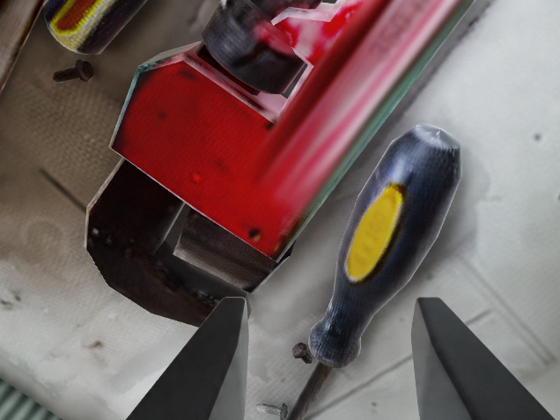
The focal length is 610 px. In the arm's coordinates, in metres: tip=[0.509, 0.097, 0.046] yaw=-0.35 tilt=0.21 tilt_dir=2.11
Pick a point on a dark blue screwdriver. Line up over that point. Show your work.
Dark blue screwdriver: at (410, 219)
Spot straight below the gripper: (369, 137)
Gap right in the picture ~ 0.015 m
Gap up in the picture ~ -0.015 m
Picture right, in the arm's axes = (cos(yaw), sin(yaw)) = (cos(-0.35), sin(-0.35)) = (0.939, -0.343)
Picture up, in the arm's axes = (-sin(yaw), cos(yaw)) = (0.343, 0.939)
Move = gap right * picture right + gap up * picture up = 0.015 * (0.939, -0.343) + (-0.015) * (0.343, 0.939) = (0.009, -0.019) m
Target = tip + move = (0.509, 0.097) + (0.009, -0.019) = (0.518, 0.078) m
Length of the move = sqrt(0.009**2 + (-0.019)**2) = 0.021 m
Lined up before moving (within 0.02 m)? 0.021 >= 0.02, so no
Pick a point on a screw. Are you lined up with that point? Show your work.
Screw: at (86, 72)
Spot straight below the gripper: (369, 137)
Gap right in the picture ~ -0.092 m
Gap up in the picture ~ 0.019 m
Picture right, in the arm's axes = (cos(yaw), sin(yaw)) = (cos(-0.35), sin(-0.35)) = (0.939, -0.343)
Picture up, in the arm's axes = (-sin(yaw), cos(yaw)) = (0.343, 0.939)
Move = gap right * picture right + gap up * picture up = -0.092 * (0.939, -0.343) + 0.019 * (0.343, 0.939) = (-0.080, 0.049) m
Target = tip + move = (0.509, 0.097) + (-0.080, 0.049) = (0.429, 0.146) m
Length of the move = sqrt((-0.080)**2 + 0.049**2) = 0.094 m
Lined up (within 0.02 m)? 0.094 >= 0.02, so no
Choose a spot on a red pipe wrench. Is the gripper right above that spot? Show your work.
Red pipe wrench: at (263, 150)
Spot straight below the gripper: (369, 137)
Gap right in the picture ~ -0.030 m
Gap up in the picture ~ 0.003 m
Picture right, in the arm's axes = (cos(yaw), sin(yaw)) = (cos(-0.35), sin(-0.35)) = (0.939, -0.343)
Picture up, in the arm's axes = (-sin(yaw), cos(yaw)) = (0.343, 0.939)
Move = gap right * picture right + gap up * picture up = -0.030 * (0.939, -0.343) + 0.003 * (0.343, 0.939) = (-0.027, 0.013) m
Target = tip + move = (0.509, 0.097) + (-0.027, 0.013) = (0.482, 0.110) m
Length of the move = sqrt((-0.027)**2 + 0.013**2) = 0.030 m
Lined up (within 0.02 m)? 0.030 >= 0.02, so no
